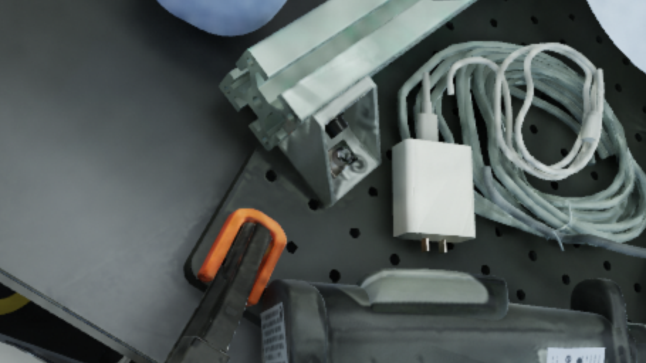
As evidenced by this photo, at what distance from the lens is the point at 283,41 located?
31.9 centimetres

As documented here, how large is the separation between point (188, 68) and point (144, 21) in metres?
0.031

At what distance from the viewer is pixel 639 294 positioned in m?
0.429

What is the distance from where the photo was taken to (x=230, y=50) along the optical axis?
36.6cm

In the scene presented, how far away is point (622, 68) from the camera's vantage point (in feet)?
1.597

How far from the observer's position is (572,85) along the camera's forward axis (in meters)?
0.442

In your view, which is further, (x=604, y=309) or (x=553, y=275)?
(x=553, y=275)

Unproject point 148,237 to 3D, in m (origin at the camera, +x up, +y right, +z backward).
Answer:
(-0.025, -0.078, -0.318)

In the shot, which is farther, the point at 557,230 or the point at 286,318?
the point at 557,230

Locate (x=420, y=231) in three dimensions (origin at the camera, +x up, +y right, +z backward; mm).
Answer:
(-24, 47, -346)

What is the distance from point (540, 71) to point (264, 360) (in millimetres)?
244

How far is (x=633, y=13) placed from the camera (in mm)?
400

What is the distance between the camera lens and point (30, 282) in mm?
290

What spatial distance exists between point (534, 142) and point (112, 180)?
24.7 cm

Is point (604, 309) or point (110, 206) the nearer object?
point (110, 206)

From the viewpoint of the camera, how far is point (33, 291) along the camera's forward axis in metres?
0.290

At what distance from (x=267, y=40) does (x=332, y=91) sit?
0.121 ft

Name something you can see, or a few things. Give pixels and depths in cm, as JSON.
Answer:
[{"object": "coiled gray cable", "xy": [597, 115], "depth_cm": 41.1}, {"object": "white power adapter", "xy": [418, 207], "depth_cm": 34.8}]
